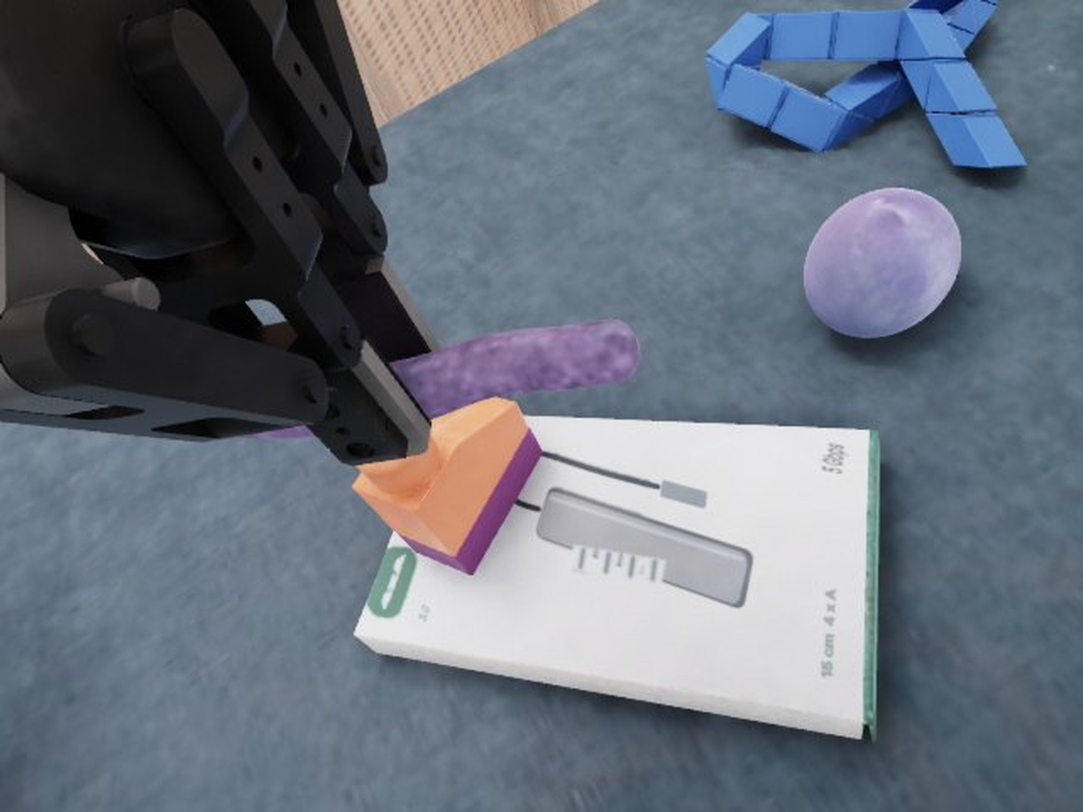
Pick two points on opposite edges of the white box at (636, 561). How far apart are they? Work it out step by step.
Physical size ≈ 11.3 cm
Edges: (613, 695), (661, 421)
Apparent size = √((661 − 613)² + (695 − 421)²) = 278 px
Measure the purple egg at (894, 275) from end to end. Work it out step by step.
Physical size ≈ 5.8 cm
Edges: (832, 213), (930, 311)
Apparent size = √((930 − 832)² + (311 − 213)²) = 139 px
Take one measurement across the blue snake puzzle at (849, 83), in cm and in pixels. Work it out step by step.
Physical size ≈ 13.7 cm
Edges: (710, 83), (981, 83)
Apparent size = 981 − 710 = 271 px
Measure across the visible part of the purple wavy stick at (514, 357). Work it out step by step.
Physical size ≈ 1.5 cm
Edges: (509, 331), (521, 392)
Apparent size = √((521 − 509)² + (392 − 331)²) = 62 px
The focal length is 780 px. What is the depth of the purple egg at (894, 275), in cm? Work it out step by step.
Distance from the camera = focal length × physical size / apparent size = 780 × 5.8 / 139 = 32.5 cm
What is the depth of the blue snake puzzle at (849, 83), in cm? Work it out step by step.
Distance from the camera = focal length × physical size / apparent size = 780 × 13.7 / 271 = 39.4 cm
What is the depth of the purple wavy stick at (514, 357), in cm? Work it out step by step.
Distance from the camera = focal length × physical size / apparent size = 780 × 1.5 / 62 = 18.9 cm
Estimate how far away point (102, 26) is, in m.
0.106
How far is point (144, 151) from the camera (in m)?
0.110
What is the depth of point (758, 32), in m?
0.432
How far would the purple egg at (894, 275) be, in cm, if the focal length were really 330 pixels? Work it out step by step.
Distance from the camera = focal length × physical size / apparent size = 330 × 5.8 / 139 = 13.8 cm
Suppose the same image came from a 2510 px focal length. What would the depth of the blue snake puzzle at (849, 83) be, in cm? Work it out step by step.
Distance from the camera = focal length × physical size / apparent size = 2510 × 13.7 / 271 = 126.9 cm
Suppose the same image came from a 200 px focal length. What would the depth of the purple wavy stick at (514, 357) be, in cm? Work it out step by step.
Distance from the camera = focal length × physical size / apparent size = 200 × 1.5 / 62 = 4.8 cm
